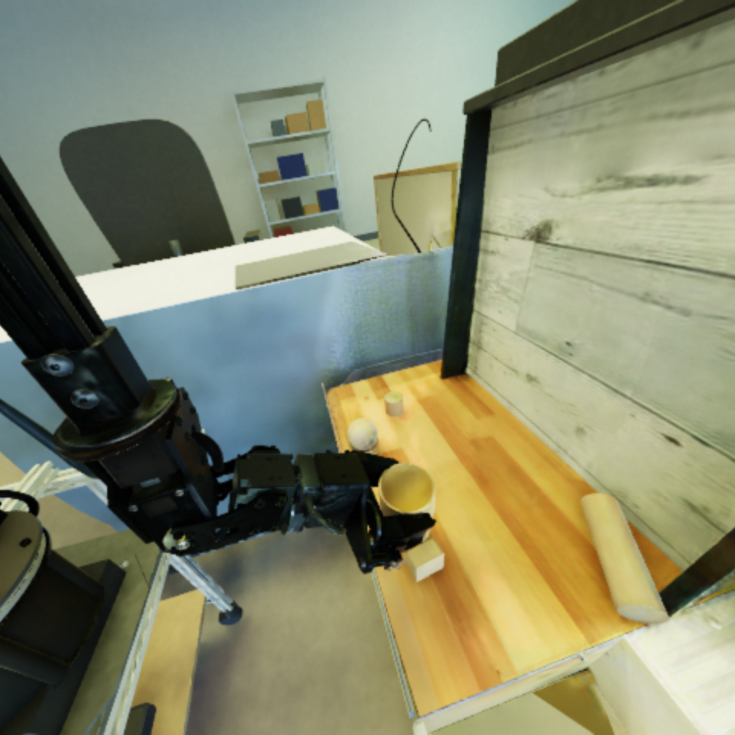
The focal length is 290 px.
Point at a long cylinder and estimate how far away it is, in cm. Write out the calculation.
Location: (630, 570)
Edges: (603, 568), (639, 552)
Apparent size = √((639 − 603)² + (568 − 552)²) = 39 px
True size ≈ 3.1 cm
Depth = focal length × true size / apparent size = 290 × 3.1 / 39 = 23.1 cm
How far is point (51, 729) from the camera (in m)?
0.162
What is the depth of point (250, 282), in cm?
54.3
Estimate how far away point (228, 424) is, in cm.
59.4
